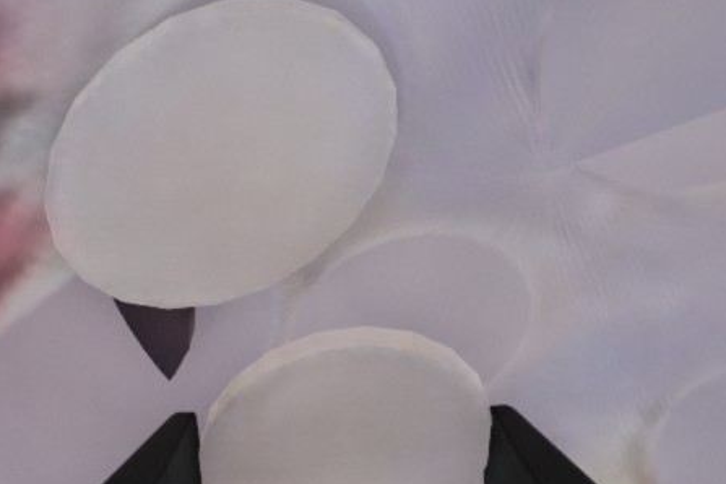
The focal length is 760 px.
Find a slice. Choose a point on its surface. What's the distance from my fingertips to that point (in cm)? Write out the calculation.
Where the fingertips would meet: pixel (343, 442), depth ~ 10.9 cm
Slice: pixel (325, 466), depth ~ 10.7 cm
Ahead = object depth - fingertip depth = 10.7 - 10.9 = -0.2 cm
Right of the fingertips ~ -0.3 cm
Down from the fingertips ~ 0.3 cm
Total distance = sqrt(ahead**2 + right**2 + down**2) = sqrt((-0.2)**2 + (-0.3)**2 + 0.3**2) = 0.5 cm
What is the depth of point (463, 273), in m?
0.129
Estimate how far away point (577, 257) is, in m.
0.127
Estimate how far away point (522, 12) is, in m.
0.107
